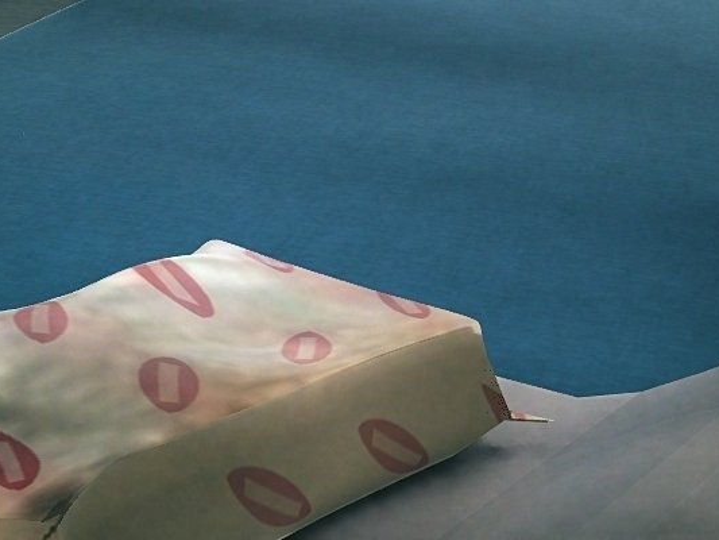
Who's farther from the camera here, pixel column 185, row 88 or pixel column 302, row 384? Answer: Pixel column 185, row 88
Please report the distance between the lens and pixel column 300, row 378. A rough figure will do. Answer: ~38 centimeters
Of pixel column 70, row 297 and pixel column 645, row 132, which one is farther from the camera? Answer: Pixel column 645, row 132
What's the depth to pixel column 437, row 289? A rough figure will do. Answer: ~56 centimeters
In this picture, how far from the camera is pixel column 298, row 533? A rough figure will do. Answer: ~39 centimeters
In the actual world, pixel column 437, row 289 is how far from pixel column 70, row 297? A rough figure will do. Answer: ~19 centimeters
